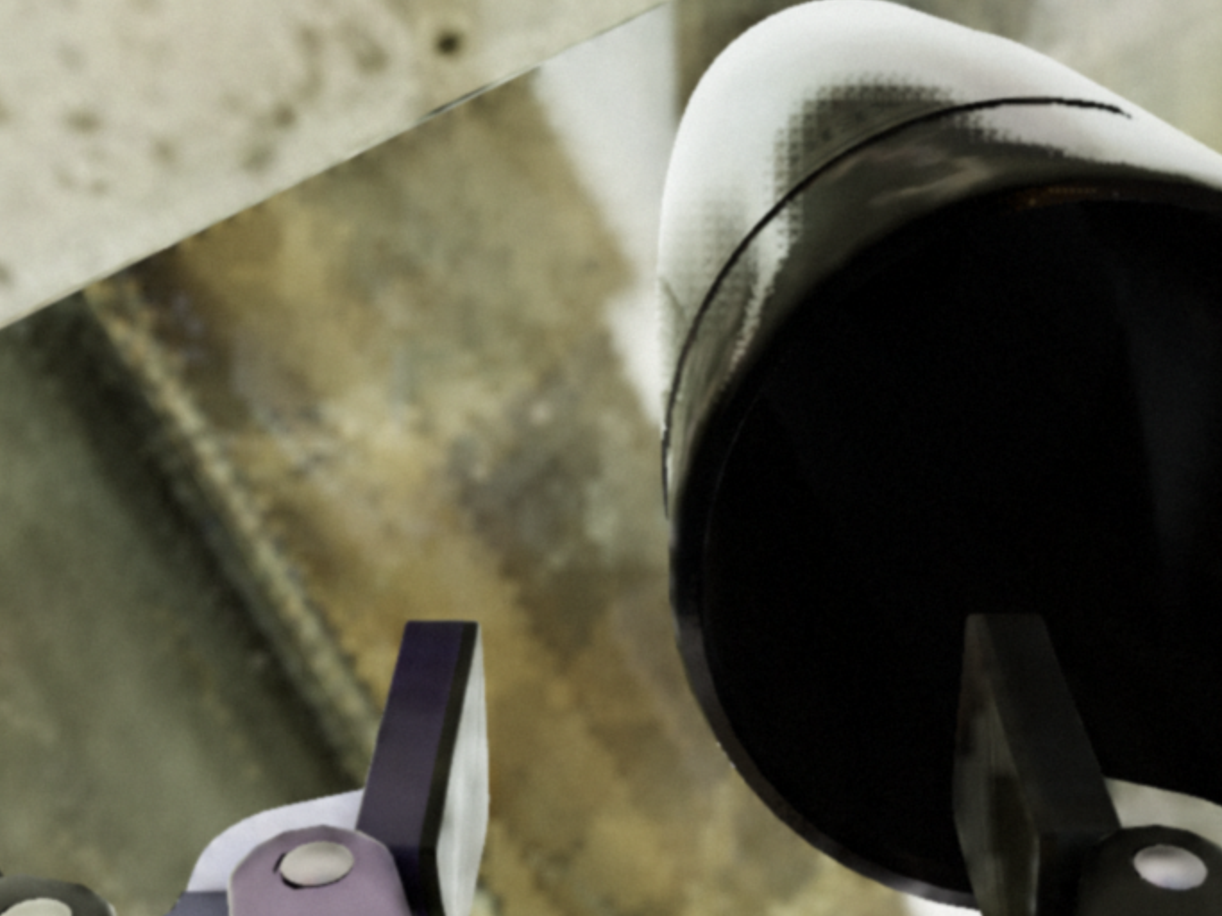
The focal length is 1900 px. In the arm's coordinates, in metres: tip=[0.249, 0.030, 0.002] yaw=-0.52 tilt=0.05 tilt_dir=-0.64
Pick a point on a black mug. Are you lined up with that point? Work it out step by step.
Black mug: pixel (1163, 476)
Spot straight below the gripper: (703, 596)
Error right in the picture ≈ 0.071 m
Error up in the picture ≈ -0.016 m, ignoring height (the point only appears above the landing spot because of the viewpoint)
Picture right, in the arm's axes = (cos(yaw), sin(yaw)) = (cos(-0.52), sin(-0.52)) = (0.868, -0.497)
Picture up, in the arm's axes = (-sin(yaw), cos(yaw)) = (0.497, 0.868)
Move = error right × picture right + error up × picture up = 0.071 × (0.868, -0.497) + (-0.016) × (0.497, 0.868) = (0.054, -0.049) m
New position = tip + move = (0.249, 0.030) + (0.054, -0.049) = (0.303, -0.019) m
Distance to move = √(0.054² + (-0.049)²) = 0.073 m
Lined up (within 0.02 m)? 0.073 ≥ 0.02, so no
